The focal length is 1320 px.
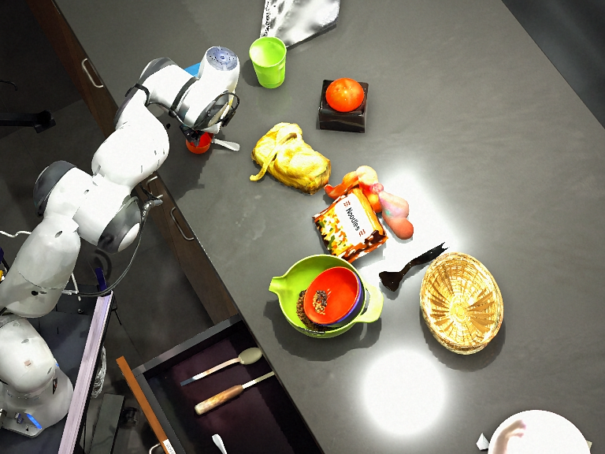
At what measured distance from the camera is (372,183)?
3.010m

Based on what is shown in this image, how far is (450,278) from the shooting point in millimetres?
2942

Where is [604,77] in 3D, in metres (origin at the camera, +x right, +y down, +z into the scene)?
(0.973, -0.481, 4.258)

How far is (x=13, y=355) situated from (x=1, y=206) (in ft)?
5.450

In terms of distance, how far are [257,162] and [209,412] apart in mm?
594

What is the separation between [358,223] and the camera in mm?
2941

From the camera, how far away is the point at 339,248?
2.950 meters

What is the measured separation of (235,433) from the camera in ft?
9.650

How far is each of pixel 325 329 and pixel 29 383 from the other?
66.9 cm

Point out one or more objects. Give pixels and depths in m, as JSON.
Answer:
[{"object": "green bowl", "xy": [291, 289], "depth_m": 2.927}, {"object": "green cup", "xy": [260, 50], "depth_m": 3.182}, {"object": "red bowl", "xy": [338, 305], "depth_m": 2.900}, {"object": "wicker basket", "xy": [458, 314], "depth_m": 2.903}, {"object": "turner", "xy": [229, 394], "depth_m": 2.961}, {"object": "yellow bag", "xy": [307, 177], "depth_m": 3.019}]

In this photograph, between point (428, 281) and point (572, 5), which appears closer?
point (428, 281)

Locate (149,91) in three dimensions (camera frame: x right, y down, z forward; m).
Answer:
(-0.318, -0.282, 2.739)

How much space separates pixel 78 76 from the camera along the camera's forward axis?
398.1cm

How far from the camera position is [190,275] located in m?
3.778

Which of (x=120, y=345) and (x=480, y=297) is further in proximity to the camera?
(x=120, y=345)

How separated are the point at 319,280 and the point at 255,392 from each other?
0.299 meters

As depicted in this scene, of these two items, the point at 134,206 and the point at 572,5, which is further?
the point at 572,5

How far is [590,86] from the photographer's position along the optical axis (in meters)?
4.246
